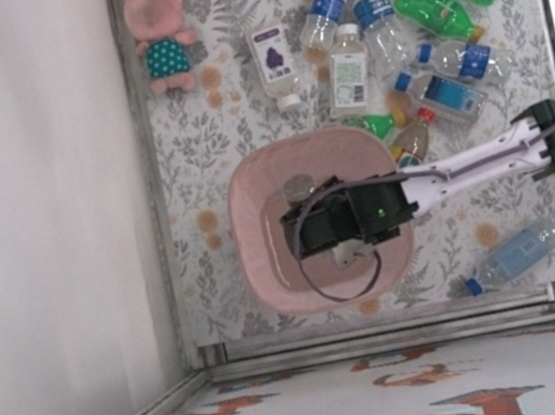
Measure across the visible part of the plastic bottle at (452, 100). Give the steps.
Physical size ≈ 13.6 cm
Endpoints: (406, 83), (482, 111)
Size in the image = sqrt((482 - 406)^2 + (111 - 83)^2) = 81 px
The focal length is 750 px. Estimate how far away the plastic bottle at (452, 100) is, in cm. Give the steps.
Depth = focal length * physical size / size in the image = 750 * 13.6 / 81 = 125.9 cm
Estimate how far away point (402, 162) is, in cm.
127.3
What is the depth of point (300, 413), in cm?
94.9
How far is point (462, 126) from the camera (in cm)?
132.0
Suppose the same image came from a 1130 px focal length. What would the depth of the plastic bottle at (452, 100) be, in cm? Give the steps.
Depth = focal length * physical size / size in the image = 1130 * 13.6 / 81 = 189.7 cm
